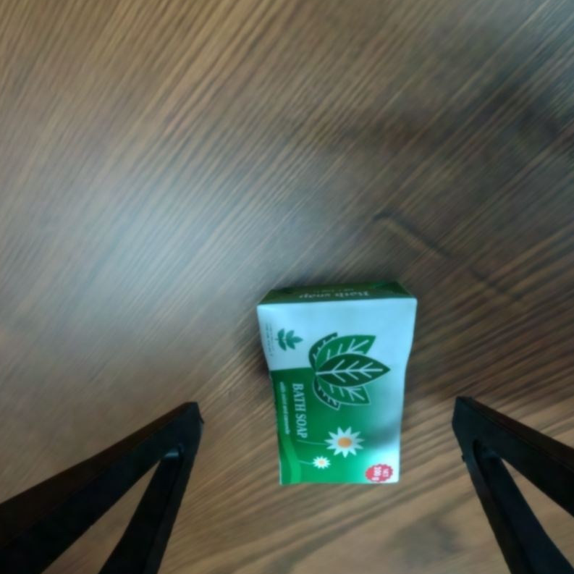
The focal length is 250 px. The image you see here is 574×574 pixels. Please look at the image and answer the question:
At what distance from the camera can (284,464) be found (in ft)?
0.35

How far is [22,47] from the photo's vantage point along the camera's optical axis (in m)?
0.10

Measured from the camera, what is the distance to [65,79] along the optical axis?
0.10 meters

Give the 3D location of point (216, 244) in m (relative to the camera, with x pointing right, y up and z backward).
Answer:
(-0.028, 0.017, -0.110)

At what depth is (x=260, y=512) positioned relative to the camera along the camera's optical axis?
159mm

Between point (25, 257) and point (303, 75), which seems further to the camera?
point (25, 257)

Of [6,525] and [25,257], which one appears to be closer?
[6,525]

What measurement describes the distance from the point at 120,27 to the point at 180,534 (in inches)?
10.60

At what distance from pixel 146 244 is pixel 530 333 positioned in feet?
0.56

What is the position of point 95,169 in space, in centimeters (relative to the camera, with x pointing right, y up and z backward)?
(-7.3, 4.5, -10.8)

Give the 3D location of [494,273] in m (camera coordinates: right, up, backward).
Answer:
(0.086, 0.005, -0.097)

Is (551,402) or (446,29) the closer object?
(446,29)

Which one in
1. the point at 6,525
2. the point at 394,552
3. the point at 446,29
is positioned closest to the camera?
the point at 6,525

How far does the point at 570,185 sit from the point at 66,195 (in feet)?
0.63

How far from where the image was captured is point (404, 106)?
86 millimetres

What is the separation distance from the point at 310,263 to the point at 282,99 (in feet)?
0.19

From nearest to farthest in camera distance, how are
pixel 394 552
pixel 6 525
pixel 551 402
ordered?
pixel 6 525, pixel 551 402, pixel 394 552

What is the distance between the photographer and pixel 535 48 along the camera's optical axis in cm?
7.6

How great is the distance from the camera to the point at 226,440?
0.14 meters

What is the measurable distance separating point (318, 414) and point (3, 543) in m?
0.08

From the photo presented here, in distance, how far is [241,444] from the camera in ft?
0.47

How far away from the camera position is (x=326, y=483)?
14.4 centimetres

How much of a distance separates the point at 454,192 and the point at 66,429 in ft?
0.76
